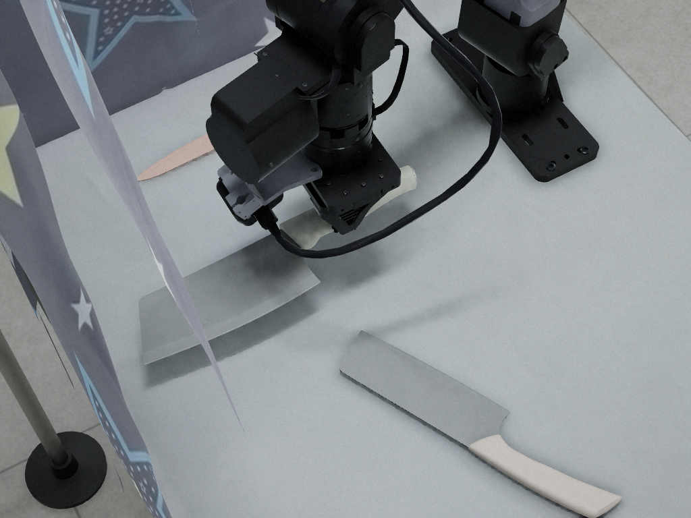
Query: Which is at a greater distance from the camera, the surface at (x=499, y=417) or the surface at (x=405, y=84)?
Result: the surface at (x=405, y=84)
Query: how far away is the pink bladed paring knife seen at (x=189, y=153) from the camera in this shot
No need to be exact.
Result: 109 centimetres
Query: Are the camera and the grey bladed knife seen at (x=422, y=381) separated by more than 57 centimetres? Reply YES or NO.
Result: YES
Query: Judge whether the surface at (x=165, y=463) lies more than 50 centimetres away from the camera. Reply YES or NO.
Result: YES
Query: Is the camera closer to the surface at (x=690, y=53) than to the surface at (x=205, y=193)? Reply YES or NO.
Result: NO
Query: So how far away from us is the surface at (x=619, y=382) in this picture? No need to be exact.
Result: 96 centimetres
